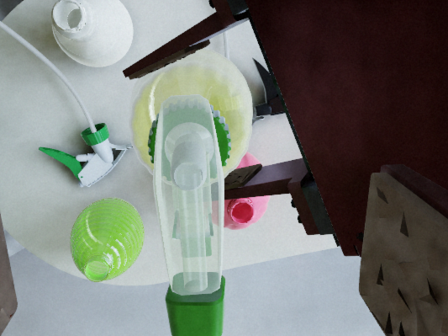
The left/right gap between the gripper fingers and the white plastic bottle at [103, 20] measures 80 mm to the left.
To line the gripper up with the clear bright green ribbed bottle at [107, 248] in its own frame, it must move 184 mm down.
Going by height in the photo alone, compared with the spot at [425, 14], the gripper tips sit lower.
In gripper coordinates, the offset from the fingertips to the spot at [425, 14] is 70 mm to the right, 36 mm up and 67 mm forward.
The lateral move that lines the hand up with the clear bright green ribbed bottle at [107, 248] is 90 mm to the left.
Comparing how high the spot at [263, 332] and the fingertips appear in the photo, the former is lower.
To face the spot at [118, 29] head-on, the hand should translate 71 mm to the left and 29 mm up.
